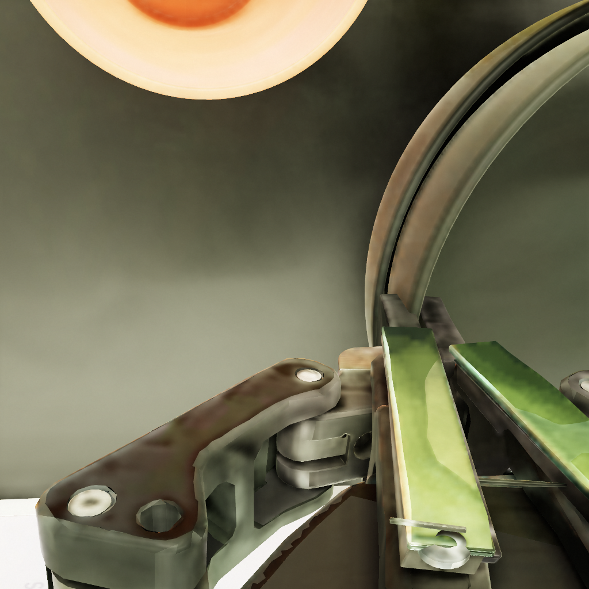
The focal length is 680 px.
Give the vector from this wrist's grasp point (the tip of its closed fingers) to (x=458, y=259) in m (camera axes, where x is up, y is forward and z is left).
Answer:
(0.020, 0.050, -0.025)

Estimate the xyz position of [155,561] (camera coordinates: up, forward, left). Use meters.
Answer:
(-0.032, 0.082, 0.017)

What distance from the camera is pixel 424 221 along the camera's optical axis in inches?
6.36

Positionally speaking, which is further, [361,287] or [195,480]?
[361,287]

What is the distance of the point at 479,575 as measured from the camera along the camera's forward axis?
2.98 inches

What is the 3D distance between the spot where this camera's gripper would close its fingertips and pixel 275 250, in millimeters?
83

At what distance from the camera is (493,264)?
23.0 cm

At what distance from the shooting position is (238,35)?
0.18m

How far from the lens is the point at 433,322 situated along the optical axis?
0.507 ft

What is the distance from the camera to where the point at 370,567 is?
0.09 meters

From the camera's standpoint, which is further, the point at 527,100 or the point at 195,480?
the point at 527,100

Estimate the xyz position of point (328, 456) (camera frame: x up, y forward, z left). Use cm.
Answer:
(-3.0, 12.7, -0.6)

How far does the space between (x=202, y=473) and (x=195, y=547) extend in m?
0.01

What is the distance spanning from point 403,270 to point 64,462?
0.17 metres

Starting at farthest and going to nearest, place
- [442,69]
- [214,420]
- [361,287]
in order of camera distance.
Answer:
[361,287], [442,69], [214,420]

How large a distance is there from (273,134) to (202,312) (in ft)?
0.23

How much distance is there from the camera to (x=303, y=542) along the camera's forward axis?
0.09 meters

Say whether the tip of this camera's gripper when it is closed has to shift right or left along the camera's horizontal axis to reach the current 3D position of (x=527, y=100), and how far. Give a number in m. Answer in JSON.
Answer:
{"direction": "right", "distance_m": 0.021}

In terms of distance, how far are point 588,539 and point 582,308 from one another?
0.591ft

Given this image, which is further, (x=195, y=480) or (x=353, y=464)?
(x=353, y=464)

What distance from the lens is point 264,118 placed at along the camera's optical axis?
0.747 feet

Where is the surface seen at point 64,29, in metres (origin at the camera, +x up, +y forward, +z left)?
(0.052, 0.132, 0.045)

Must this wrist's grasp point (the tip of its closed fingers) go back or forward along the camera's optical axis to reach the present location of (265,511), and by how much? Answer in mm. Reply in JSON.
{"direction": "back", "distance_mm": 53}

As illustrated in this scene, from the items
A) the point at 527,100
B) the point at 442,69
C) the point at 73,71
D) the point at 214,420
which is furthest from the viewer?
the point at 442,69

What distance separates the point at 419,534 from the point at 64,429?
21.3 centimetres

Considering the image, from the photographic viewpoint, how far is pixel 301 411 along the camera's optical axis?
0.385ft

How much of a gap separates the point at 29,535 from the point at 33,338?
0.261 feet
